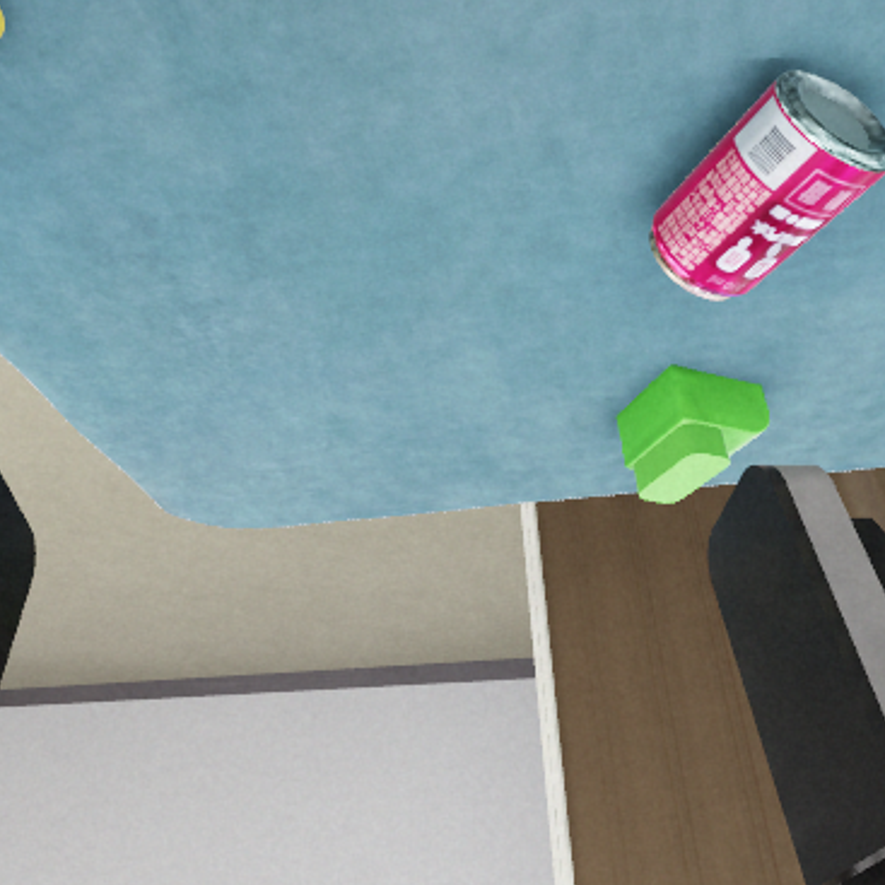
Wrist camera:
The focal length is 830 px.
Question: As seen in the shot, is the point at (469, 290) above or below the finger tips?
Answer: above

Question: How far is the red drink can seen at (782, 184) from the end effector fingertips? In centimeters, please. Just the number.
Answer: 26.7

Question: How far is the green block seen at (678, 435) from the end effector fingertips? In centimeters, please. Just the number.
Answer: 40.4

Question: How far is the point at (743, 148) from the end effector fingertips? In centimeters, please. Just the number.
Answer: 27.2

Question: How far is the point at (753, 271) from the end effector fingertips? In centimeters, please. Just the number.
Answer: 28.9

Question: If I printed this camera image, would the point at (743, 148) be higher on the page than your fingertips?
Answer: yes

